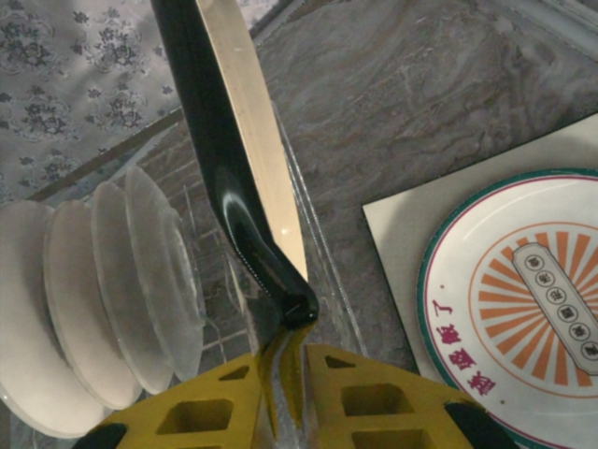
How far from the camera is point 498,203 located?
33.2 cm

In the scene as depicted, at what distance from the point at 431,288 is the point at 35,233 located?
0.32 meters

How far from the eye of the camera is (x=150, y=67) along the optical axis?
496 millimetres

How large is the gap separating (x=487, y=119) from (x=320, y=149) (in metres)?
0.16

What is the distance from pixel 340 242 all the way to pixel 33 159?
38.2 centimetres

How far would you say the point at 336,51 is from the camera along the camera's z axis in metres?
0.46

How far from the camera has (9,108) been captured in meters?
0.44

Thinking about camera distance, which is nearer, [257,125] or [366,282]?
[257,125]

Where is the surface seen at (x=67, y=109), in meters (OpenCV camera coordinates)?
(-0.265, -0.131, 0.476)

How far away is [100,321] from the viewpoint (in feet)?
1.00

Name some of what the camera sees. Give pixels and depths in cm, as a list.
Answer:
- curved slab (235, 152): 3.7 cm
- wire dish rack (154, 127): 38.0 cm

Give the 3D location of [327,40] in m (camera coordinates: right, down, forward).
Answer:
(0.032, -0.208, 0.471)

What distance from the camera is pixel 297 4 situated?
524mm

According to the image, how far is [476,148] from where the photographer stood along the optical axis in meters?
0.38

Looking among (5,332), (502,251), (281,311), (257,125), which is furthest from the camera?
(502,251)

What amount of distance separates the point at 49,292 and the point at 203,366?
0.618 feet

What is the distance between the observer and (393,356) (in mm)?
353

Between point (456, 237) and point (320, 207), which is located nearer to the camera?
point (456, 237)
